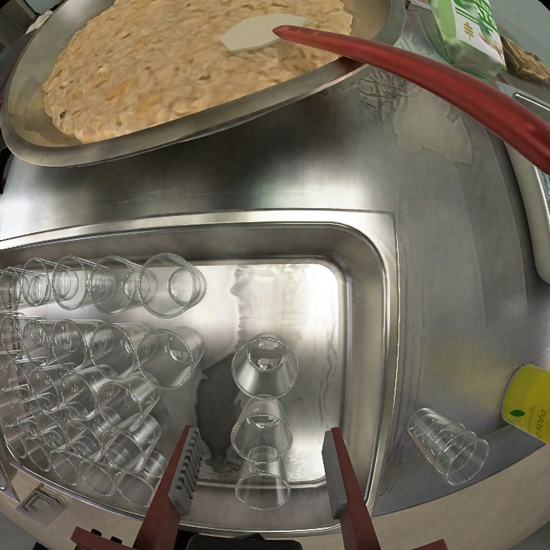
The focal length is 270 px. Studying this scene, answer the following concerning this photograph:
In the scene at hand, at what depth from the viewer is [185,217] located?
0.651ft

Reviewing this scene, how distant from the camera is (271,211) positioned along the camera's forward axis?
0.20m

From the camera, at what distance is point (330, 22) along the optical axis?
18.9cm

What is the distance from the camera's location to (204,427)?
25.0 cm

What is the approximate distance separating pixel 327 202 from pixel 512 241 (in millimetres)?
275

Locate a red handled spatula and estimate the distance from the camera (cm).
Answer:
(255, 29), 17.4 cm

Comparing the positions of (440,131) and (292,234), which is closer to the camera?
(292,234)

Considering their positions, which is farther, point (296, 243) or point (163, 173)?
point (163, 173)

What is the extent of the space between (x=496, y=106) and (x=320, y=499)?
362 mm

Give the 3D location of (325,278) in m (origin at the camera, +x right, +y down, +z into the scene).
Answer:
(0.050, 0.003, 0.259)

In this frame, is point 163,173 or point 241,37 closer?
point 241,37

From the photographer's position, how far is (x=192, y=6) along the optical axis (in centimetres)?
18.9

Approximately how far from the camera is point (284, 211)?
7.83 inches

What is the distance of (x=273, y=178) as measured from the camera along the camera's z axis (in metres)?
0.27

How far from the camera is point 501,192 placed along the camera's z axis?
0.883ft

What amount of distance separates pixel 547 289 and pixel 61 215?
71.0 cm

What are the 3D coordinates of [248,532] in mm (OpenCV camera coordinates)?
(-27, 264, 182)

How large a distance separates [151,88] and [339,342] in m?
0.30
